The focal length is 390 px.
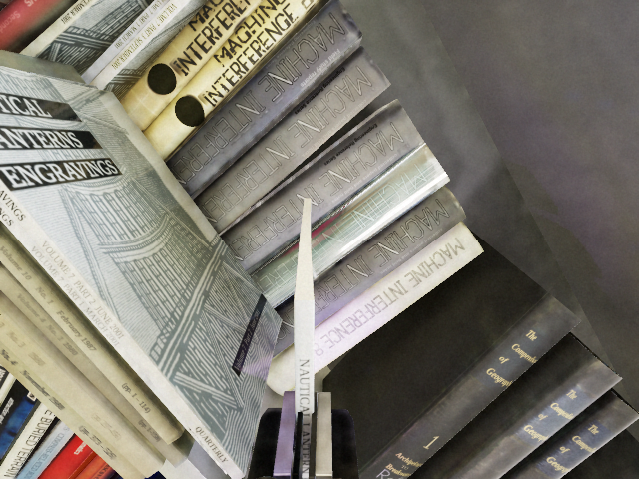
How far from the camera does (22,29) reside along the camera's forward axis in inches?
10.45

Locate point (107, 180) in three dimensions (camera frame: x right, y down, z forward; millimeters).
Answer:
(-131, -37, 242)

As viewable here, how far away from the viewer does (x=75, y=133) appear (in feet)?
0.786

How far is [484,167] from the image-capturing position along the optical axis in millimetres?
501

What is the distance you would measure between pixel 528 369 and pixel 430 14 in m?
0.380

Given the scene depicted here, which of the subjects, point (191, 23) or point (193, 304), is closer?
point (193, 304)

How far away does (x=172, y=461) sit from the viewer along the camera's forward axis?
0.217 meters

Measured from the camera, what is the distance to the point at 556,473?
335 millimetres

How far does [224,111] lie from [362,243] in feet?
0.544

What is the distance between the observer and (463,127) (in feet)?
1.599

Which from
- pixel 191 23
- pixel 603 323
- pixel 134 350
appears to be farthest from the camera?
pixel 603 323

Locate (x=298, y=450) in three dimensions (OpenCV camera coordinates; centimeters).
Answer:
(-0.6, 5.8, 10.8)

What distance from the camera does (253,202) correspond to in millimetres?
350

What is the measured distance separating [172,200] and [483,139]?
381mm

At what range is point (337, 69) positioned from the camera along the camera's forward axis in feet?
1.051

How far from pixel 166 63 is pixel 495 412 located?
39.8cm

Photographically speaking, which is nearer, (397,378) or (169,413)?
(169,413)
